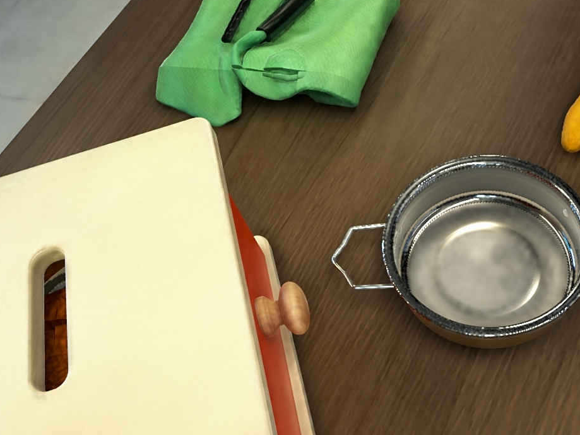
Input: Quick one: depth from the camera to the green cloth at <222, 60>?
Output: 43.4cm
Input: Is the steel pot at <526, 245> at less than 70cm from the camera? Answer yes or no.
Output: yes
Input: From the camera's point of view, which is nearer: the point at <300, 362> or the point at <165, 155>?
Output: the point at <165, 155>
